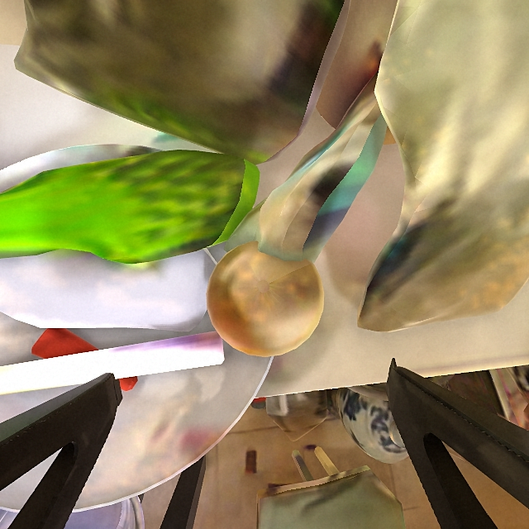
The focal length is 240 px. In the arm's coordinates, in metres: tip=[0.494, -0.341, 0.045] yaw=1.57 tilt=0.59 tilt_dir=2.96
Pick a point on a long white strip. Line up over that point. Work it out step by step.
Long white strip: at (152, 355)
Going straight down, the gripper lands at: (247, 365)
Gap right in the image ≈ -0.051 m
Gap up in the image ≈ 0.005 m
Image right, in the arm's axes = (cos(yaw), sin(yaw)) = (cos(1.57), sin(1.57)) = (0.001, 1.000)
Image up, in the arm's axes = (-sin(yaw), cos(yaw)) = (-1.000, 0.001)
Move = gap right × image right + gap up × image up = -0.051 × (0.001, 1.000) + 0.005 × (-1.000, 0.001) = (-0.005, -0.051) m
Goal = tip + move = (0.494, -0.341) + (-0.005, -0.051) = (0.489, -0.392) m
Length of the move = √((-0.005)² + (-0.051)²) = 0.051 m
Lined up already (within 0.02 m)? 0.051 ≥ 0.02, so no
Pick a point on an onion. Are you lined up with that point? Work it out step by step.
Onion: at (244, 286)
Going straight down, the gripper lands at: (247, 365)
Gap right in the image ≈ -0.003 m
Gap up in the image ≈ 0.037 m
Image right, in the arm's axes = (cos(yaw), sin(yaw)) = (cos(1.57), sin(1.57)) = (0.001, 1.000)
Image up, in the arm's axes = (-sin(yaw), cos(yaw)) = (-1.000, 0.001)
Move = gap right × image right + gap up × image up = -0.003 × (0.001, 1.000) + 0.037 × (-1.000, 0.001) = (-0.037, -0.003) m
Goal = tip + move = (0.494, -0.341) + (-0.037, -0.003) = (0.457, -0.344) m
Length of the move = √((-0.037)² + (-0.003)²) = 0.037 m
Lined up (within 0.02 m)? 0.037 ≥ 0.02, so no
